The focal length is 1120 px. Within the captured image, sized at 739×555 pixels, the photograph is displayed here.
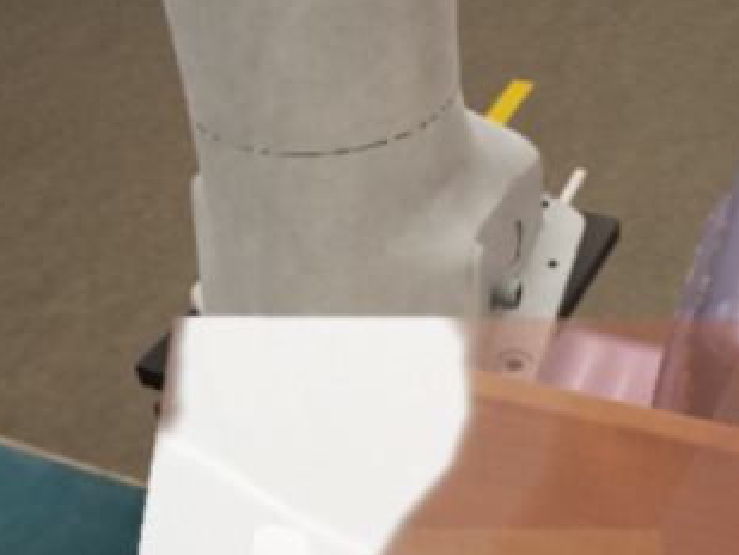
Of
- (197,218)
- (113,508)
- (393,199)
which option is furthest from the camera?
(197,218)

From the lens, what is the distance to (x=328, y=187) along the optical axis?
16.74 inches

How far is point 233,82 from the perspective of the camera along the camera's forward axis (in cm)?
40.8

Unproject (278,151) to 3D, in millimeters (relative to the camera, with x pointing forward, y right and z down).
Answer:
(419, -33, -46)

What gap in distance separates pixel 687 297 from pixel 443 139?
0.873 feet

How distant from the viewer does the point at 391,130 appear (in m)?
0.419

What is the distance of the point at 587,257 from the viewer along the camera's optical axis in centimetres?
57.6

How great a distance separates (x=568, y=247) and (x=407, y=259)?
0.156 m

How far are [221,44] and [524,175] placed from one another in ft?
0.611

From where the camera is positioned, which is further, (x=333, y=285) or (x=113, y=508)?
(x=113, y=508)

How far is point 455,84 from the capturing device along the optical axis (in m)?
0.445

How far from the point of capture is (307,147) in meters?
0.415

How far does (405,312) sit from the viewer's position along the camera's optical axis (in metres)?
0.462

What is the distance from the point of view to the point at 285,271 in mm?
451

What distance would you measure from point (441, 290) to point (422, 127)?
2.79 inches

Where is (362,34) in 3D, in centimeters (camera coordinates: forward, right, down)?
(39.2, -0.2, -8.4)

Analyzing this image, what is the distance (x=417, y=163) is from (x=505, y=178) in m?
0.084

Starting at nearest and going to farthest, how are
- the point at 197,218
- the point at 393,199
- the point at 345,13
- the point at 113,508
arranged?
the point at 345,13
the point at 393,199
the point at 113,508
the point at 197,218

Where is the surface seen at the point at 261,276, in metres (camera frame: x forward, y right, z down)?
(0.459, -0.044, 0.000)

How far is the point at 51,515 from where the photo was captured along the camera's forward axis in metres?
0.481

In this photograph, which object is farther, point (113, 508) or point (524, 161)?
point (524, 161)

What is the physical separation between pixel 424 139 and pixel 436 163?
0.59 inches
